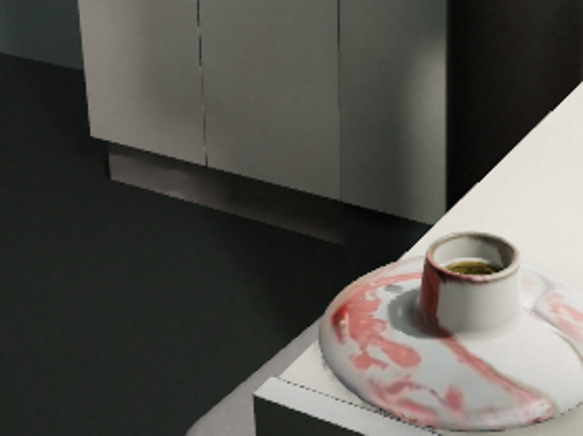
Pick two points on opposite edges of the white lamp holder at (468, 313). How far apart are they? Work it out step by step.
Real size ≈ 8.6 cm
Edge pixels: (414, 423), (522, 259)
Size in the image = sqrt((522 - 414)^2 + (423 - 259)^2) = 196 px
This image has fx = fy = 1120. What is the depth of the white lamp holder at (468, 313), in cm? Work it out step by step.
Distance = focal length * real size / size in the image = 1120 * 8.6 / 196 = 49.1 cm
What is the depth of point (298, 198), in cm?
209.6
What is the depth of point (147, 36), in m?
2.103
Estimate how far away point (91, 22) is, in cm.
217.1
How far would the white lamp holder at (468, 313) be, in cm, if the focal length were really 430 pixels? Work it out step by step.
Distance = focal length * real size / size in the image = 430 * 8.6 / 196 = 18.9 cm
